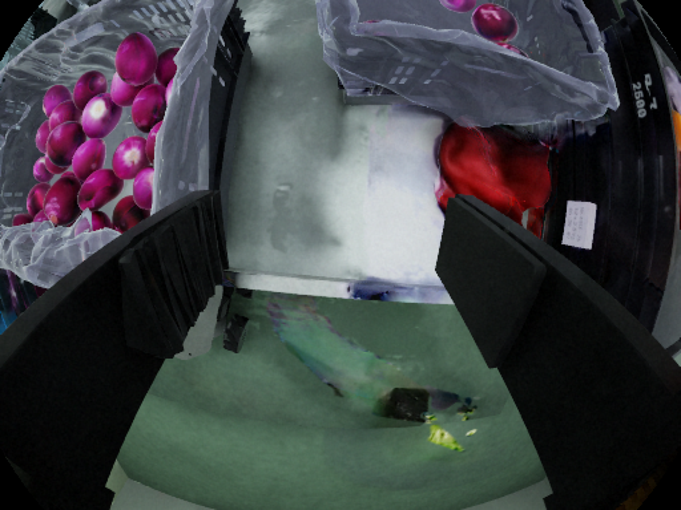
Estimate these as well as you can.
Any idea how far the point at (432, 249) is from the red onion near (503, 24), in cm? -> roughly 44.8 cm
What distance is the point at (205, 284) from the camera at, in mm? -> roughly 71 mm
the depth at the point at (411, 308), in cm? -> roughly 130.1 cm
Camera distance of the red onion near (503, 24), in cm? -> roughly 29.0 cm
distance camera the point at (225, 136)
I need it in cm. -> roughly 31.9 cm
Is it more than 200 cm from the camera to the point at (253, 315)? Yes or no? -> no
